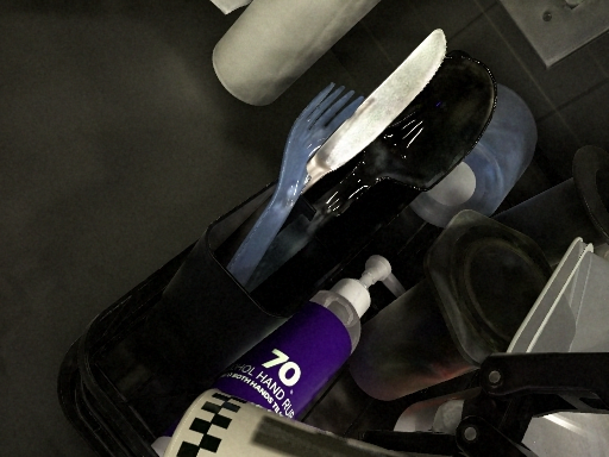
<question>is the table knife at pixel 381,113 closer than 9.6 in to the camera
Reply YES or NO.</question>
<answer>NO</answer>
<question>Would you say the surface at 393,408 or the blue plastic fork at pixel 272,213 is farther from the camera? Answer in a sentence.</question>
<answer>Comparing how far the surface at 393,408 and the blue plastic fork at pixel 272,213 are from the camera, the farther is the surface at 393,408.</answer>
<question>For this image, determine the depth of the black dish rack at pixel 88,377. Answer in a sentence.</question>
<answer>From where the picture was taken, the black dish rack at pixel 88,377 is about 11.2 in away.</answer>
